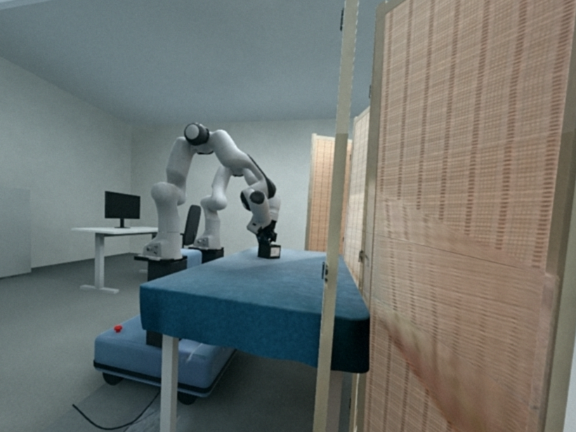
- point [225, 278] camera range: 35.3 inches
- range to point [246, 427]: 38.5 inches
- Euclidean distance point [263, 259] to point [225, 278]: 21.1 inches
